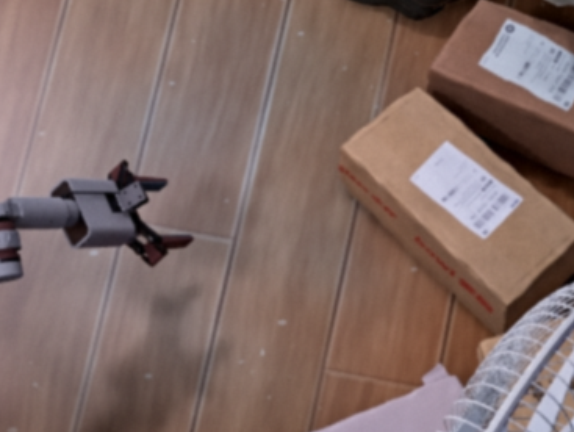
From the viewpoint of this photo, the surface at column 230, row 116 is 4.42 meters away.
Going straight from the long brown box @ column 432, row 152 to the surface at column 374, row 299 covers 0.21 meters.
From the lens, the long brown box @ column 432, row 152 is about 4.26 meters away.
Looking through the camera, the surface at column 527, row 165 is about 4.39 meters away.
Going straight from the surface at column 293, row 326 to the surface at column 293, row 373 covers 0.07 meters.
